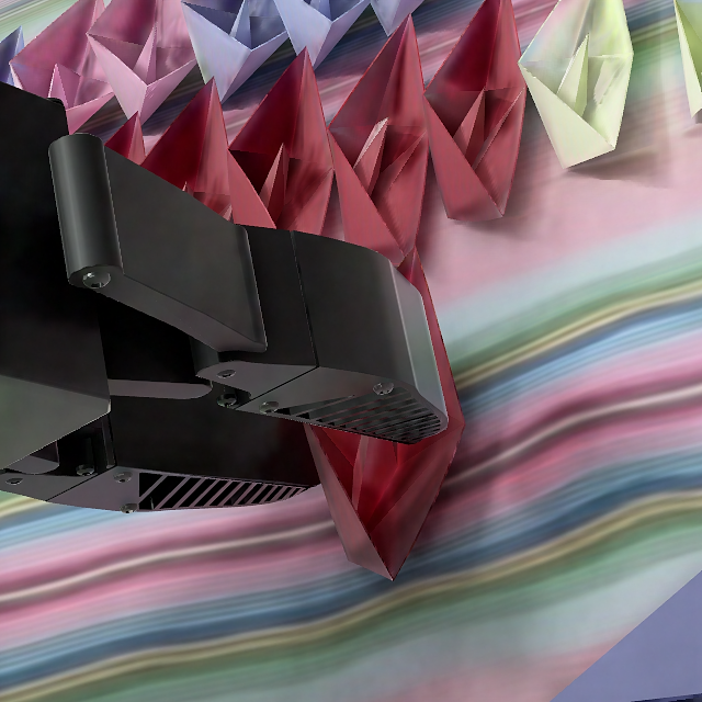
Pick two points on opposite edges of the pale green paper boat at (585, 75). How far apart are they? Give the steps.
Physical size ≈ 2.7 cm
Edge pixels: (532, 95), (632, 58)
Size in the image = √((632 - 532)² + (95 - 58)²) = 107 px
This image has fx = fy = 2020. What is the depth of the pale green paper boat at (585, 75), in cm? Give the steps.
Distance from the camera = focal length · physical size / size in the image = 2020 · 2.7 / 107 = 51.0 cm
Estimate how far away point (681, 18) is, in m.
0.497
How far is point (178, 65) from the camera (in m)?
0.621
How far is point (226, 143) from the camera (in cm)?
55.2
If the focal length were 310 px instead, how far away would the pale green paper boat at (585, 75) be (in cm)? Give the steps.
Distance from the camera = focal length · physical size / size in the image = 310 · 2.7 / 107 = 7.8 cm
